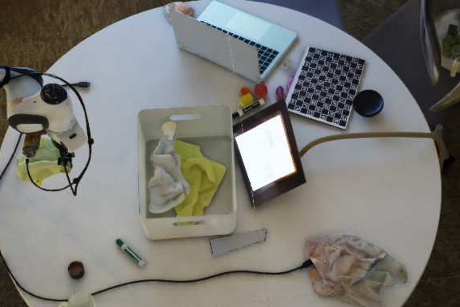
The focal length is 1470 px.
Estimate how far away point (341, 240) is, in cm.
438.9
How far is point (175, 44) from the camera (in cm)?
482.1
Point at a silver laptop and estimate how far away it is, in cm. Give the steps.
Location: (263, 48)
Opposite edges: (169, 14), (280, 59)
Span in the image = sqrt((280 - 169)^2 + (59 - 14)^2) = 120 px
True span ≈ 39.4 cm
Depth = focal length * true span / span in the image = 1470 * 39.4 / 120 = 482.6 cm
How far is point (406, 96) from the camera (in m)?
4.689
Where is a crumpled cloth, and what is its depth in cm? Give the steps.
Location: (322, 271)
Opposite edges: (309, 265), (379, 261)
Span in the image = sqrt((379 - 309)^2 + (265 - 261)^2) = 70 px
True span ≈ 21.3 cm
Depth = focal length * true span / span in the image = 1470 * 21.3 / 70 = 447.3 cm
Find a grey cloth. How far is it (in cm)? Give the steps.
Location: (163, 193)
Opposite edges: (169, 121), (169, 209)
Span in the image = 209 - 121 = 88 px
True span ≈ 27.9 cm
Depth = focal length * true span / span in the image = 1470 * 27.9 / 88 = 466.1 cm
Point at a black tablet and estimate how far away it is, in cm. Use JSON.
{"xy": [271, 141], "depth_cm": 453.4}
